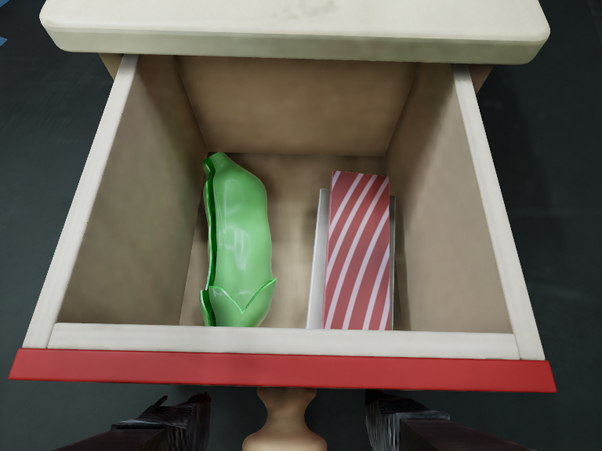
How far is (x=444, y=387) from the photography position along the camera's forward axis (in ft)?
0.235

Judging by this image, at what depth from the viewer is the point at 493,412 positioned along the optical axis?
0.157 meters

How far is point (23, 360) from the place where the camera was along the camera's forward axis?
0.240 feet

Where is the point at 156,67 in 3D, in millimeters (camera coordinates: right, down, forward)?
(-53, -58, 127)

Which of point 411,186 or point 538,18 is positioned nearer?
point 538,18

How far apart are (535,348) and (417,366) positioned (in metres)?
0.027

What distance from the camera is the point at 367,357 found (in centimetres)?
7.4

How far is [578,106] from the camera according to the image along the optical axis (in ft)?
0.780

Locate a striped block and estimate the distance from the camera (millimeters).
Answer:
(367,217), 145 millimeters

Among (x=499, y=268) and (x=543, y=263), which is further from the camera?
(x=543, y=263)

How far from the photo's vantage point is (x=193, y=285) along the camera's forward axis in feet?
0.542

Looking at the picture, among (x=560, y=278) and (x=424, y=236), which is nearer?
(x=424, y=236)

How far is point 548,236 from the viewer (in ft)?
0.641

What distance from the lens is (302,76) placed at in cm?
15.0

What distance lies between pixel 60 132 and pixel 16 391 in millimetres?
151

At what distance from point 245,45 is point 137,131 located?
0.147 feet

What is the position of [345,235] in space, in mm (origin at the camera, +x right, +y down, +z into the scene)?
(18, 4, 142)
